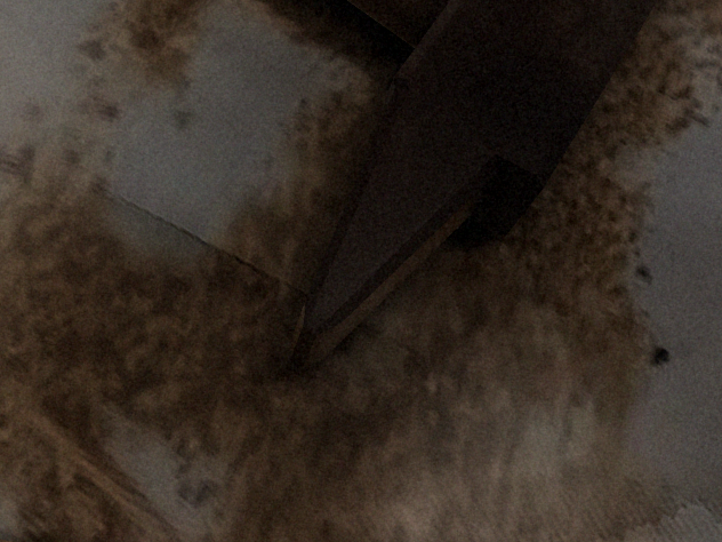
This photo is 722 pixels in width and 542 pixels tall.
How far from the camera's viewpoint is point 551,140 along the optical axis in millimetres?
130

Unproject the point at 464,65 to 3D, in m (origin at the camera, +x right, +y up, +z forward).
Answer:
(0.013, 0.026, 0.131)

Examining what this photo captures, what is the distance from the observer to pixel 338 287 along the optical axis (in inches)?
4.69

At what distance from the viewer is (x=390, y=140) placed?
12.6 cm

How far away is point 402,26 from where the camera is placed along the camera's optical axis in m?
0.14

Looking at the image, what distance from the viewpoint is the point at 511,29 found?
134 millimetres

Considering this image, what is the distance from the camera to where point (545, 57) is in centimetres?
13.3

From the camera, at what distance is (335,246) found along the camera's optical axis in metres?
0.12

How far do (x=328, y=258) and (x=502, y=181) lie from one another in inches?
1.04

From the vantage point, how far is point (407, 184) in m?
0.12

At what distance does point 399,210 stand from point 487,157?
0.01 meters

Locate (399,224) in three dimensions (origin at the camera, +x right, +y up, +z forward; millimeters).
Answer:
(5, 5, 123)

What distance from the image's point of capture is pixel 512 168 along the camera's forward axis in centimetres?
12.9

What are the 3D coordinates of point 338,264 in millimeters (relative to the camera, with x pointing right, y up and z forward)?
(-2, 1, 120)

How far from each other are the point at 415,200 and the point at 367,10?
35mm

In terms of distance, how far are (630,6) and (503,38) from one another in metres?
0.02
